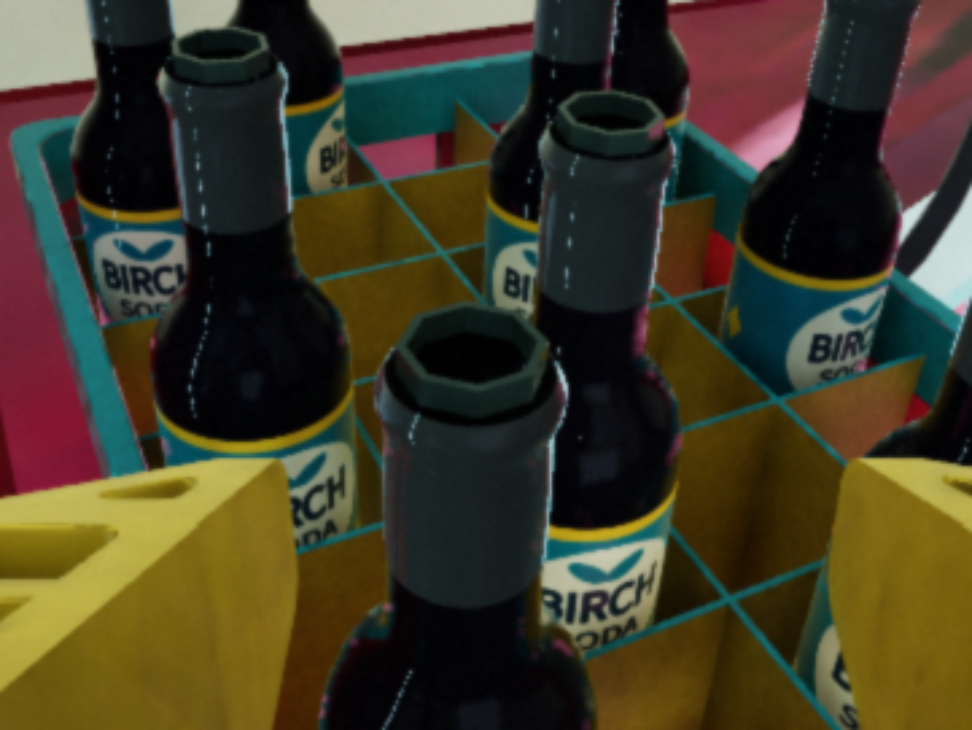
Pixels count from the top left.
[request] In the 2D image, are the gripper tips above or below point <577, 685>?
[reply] above
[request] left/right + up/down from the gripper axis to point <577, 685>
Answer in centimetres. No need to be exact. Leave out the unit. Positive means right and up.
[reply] 1, -9
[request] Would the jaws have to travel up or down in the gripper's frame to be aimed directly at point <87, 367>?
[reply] down
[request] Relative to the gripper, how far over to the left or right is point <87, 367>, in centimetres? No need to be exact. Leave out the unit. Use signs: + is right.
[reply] -13
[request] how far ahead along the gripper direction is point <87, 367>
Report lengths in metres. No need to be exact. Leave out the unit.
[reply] 0.21
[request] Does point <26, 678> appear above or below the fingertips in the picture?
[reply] below
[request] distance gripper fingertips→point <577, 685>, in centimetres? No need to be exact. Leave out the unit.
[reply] 12
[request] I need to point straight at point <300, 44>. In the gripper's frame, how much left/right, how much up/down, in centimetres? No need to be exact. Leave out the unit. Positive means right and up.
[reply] -9, -4
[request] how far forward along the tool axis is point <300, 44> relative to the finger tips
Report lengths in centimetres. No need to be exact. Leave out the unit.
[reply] 36
